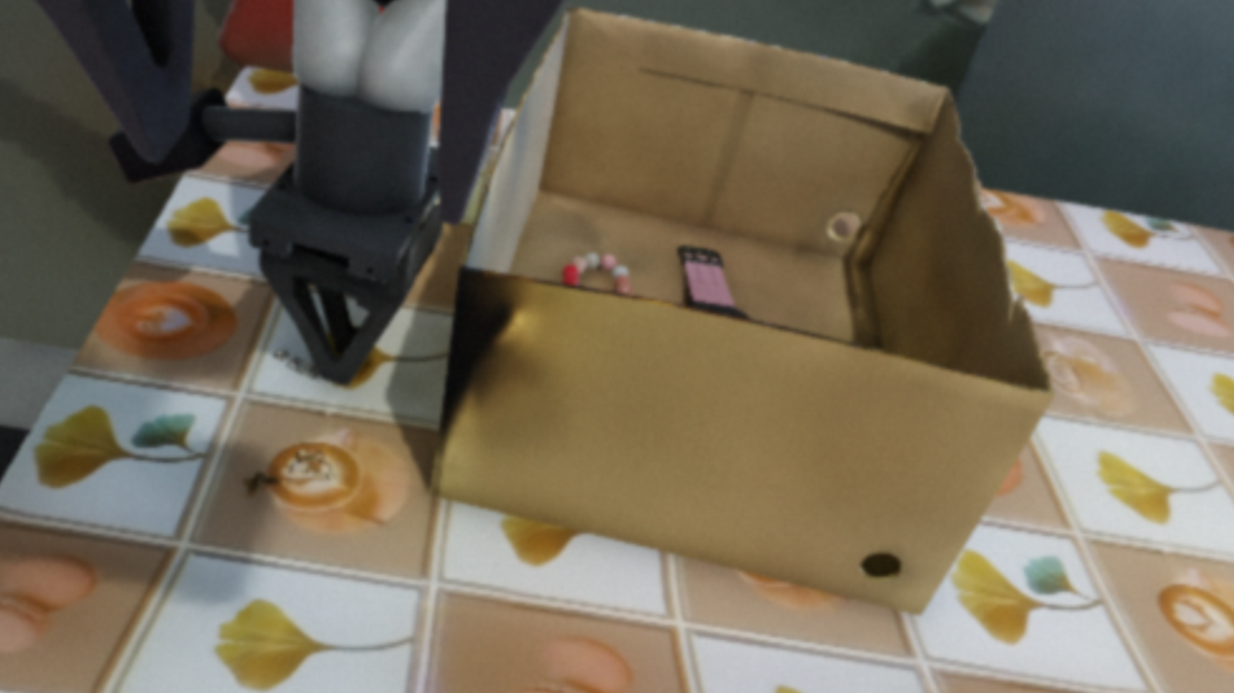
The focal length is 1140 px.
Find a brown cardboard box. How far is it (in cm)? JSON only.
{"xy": [911, 451], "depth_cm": 44.5}
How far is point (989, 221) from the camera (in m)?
0.534
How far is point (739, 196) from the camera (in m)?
0.711
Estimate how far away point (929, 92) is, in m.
0.650
